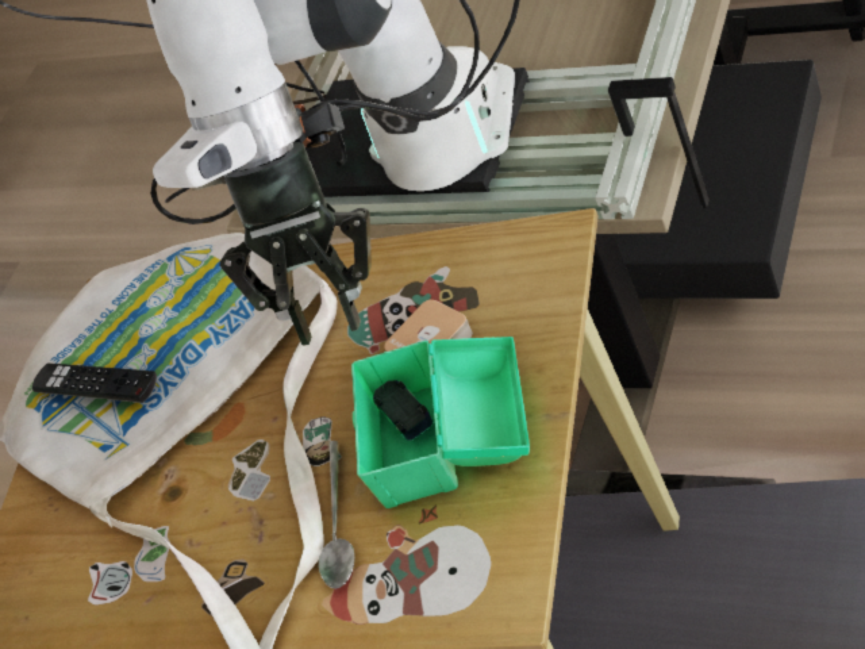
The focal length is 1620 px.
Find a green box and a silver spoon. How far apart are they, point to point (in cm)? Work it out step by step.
Green box: pixel (461, 411), depth ≈ 149.4 cm
Silver spoon: pixel (339, 561), depth ≈ 144.8 cm
Gap across the image ≈ 17.1 cm
Depth gap = 149.4 - 144.8 = 4.6 cm
Straight-line distance = √(gap across the image² + depth gap²) = √(17.1² + 4.6²) = 17.7 cm
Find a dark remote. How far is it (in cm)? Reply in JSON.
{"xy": [43, 381], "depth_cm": 172.2}
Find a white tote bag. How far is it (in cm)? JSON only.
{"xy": [187, 331], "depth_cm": 170.8}
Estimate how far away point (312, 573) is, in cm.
145.2
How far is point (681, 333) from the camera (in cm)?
276.3
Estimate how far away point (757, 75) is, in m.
2.843
